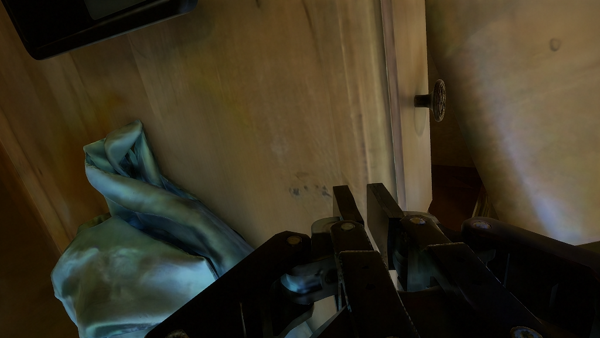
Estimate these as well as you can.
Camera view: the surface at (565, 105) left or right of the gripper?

right

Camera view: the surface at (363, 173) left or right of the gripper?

right

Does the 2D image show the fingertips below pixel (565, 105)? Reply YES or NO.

YES

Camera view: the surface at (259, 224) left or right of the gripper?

left

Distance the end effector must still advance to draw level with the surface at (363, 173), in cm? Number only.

6.5

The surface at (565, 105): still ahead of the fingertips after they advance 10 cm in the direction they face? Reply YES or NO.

YES

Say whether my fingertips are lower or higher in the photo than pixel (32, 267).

higher

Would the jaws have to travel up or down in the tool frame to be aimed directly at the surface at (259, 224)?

down

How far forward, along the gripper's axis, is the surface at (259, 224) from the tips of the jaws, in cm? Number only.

12.2

